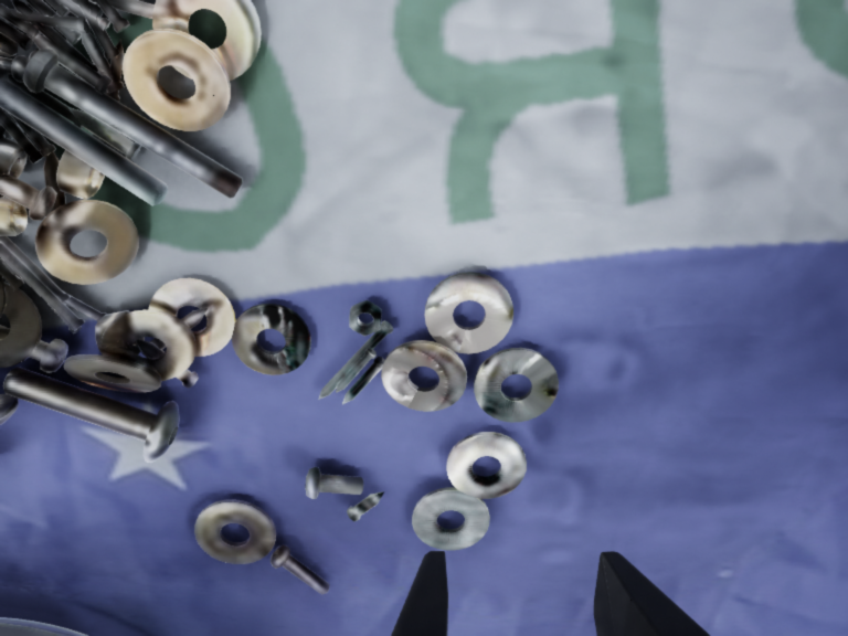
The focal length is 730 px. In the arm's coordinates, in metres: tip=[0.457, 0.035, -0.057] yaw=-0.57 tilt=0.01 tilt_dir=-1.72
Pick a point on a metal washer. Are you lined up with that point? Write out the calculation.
Metal washer: pixel (455, 459)
Going straight down, the gripper lands at: (503, 478)
Offset right in the picture ≈ -0.010 m
Offset up in the picture ≈ 0.004 m
Picture right, in the arm's axes = (cos(yaw), sin(yaw)) = (cos(-0.57), sin(-0.57)) = (0.842, -0.540)
Picture up, in the arm's axes = (-sin(yaw), cos(yaw)) = (0.540, 0.842)
Move = offset right * picture right + offset up * picture up = -0.010 * (0.842, -0.540) + 0.004 * (0.540, 0.842) = (-0.006, 0.009) m
New position = tip + move = (0.457, 0.035) + (-0.006, 0.009) = (0.451, 0.044) m
Distance to move = sqrt((-0.006)^2 + 0.009^2) = 0.011 m
Lined up (within 0.02 m)? 0.011 < 0.02, so yes
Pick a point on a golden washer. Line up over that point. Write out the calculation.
Golden washer: pixel (54, 228)
Going straight down, the gripper lands at: (503, 478)
Offset right in the picture ≈ -0.078 m
Offset up in the picture ≈ 0.057 m
Picture right, in the arm's axes = (cos(yaw), sin(yaw)) = (cos(-0.57), sin(-0.57)) = (0.842, -0.540)
Picture up, in the arm's axes = (-sin(yaw), cos(yaw)) = (0.540, 0.842)
Move = offset right * picture right + offset up * picture up = -0.078 * (0.842, -0.540) + 0.057 * (0.540, 0.842) = (-0.035, 0.090) m
New position = tip + move = (0.457, 0.035) + (-0.035, 0.090) = (0.422, 0.125) m
Distance to move = sqrt((-0.035)^2 + 0.090^2) = 0.097 m
Lined up to begin with (within 0.02 m)? 0.097 >= 0.02, so no
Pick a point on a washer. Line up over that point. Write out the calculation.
Washer: pixel (441, 310)
Going straight down, the gripper lands at: (503, 478)
Offset right in the picture ≈ -0.014 m
Offset up in the picture ≈ 0.039 m
Picture right, in the arm's axes = (cos(yaw), sin(yaw)) = (cos(-0.57), sin(-0.57)) = (0.842, -0.540)
Picture up, in the arm's axes = (-sin(yaw), cos(yaw)) = (0.540, 0.842)
Move = offset right * picture right + offset up * picture up = -0.014 * (0.842, -0.540) + 0.039 * (0.540, 0.842) = (0.009, 0.040) m
New position = tip + move = (0.457, 0.035) + (0.009, 0.040) = (0.466, 0.075) m
Distance to move = sqrt(0.009^2 + 0.040^2) = 0.041 m
Lined up to begin with (within 0.02 m)? 0.041 >= 0.02, so no
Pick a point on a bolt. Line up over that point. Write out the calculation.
Bolt: pixel (125, 420)
Going straight down, the gripper lands at: (503, 478)
Offset right in the picture ≈ -0.073 m
Offset up in the picture ≈ 0.018 m
Picture right, in the arm's axes = (cos(yaw), sin(yaw)) = (cos(-0.57), sin(-0.57)) = (0.842, -0.540)
Picture up, in the arm's axes = (-sin(yaw), cos(yaw)) = (0.540, 0.842)
Move = offset right * picture right + offset up * picture up = -0.073 * (0.842, -0.540) + 0.018 * (0.540, 0.842) = (-0.052, 0.055) m
New position = tip + move = (0.457, 0.035) + (-0.052, 0.055) = (0.405, 0.090) m
Distance to move = sqrt((-0.052)^2 + 0.055^2) = 0.076 m
Lined up to begin with (within 0.02 m)? 0.076 >= 0.02, so no
